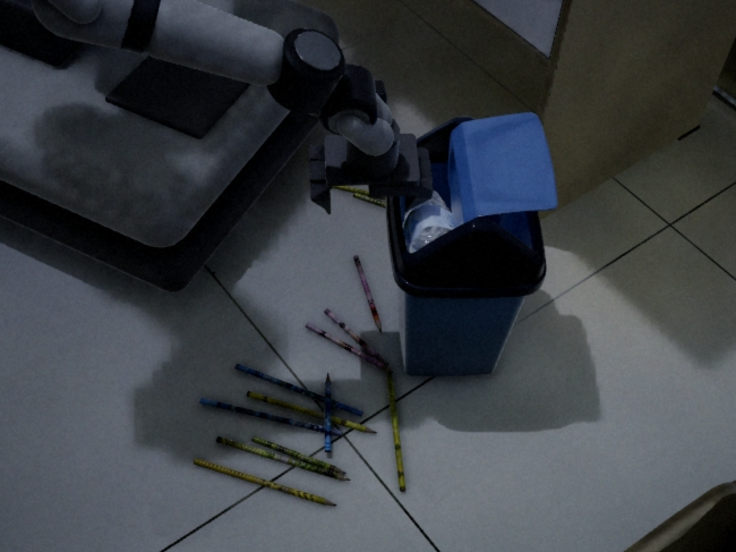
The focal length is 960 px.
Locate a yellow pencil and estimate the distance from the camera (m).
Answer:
(400, 459), 1.174 m

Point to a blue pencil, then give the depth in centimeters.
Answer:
(281, 419), 120.4 centimeters

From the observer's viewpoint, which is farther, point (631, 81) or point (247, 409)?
point (631, 81)

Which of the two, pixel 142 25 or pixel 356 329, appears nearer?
pixel 142 25

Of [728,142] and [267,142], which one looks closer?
[267,142]

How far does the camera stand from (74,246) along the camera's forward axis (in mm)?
1286

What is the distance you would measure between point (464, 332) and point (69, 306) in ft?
1.77

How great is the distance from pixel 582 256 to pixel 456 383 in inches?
11.55

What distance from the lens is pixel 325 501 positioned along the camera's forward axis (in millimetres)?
1139

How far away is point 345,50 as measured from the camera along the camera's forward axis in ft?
5.44

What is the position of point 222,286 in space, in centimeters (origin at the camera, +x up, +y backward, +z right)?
(-1.4, -133.7, -20.1)

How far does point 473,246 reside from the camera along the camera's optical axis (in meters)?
1.02

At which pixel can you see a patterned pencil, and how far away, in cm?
(229, 442), 118.2 cm

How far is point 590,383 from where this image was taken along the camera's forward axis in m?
1.26

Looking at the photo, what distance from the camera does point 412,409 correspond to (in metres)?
1.23

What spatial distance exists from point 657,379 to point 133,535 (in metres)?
0.69

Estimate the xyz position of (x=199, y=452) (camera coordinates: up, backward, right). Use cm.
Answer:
(-21.5, -118.0, -20.5)

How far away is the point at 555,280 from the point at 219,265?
0.48 m

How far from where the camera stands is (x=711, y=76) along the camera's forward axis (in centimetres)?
146.7

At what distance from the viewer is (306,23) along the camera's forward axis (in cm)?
139.1
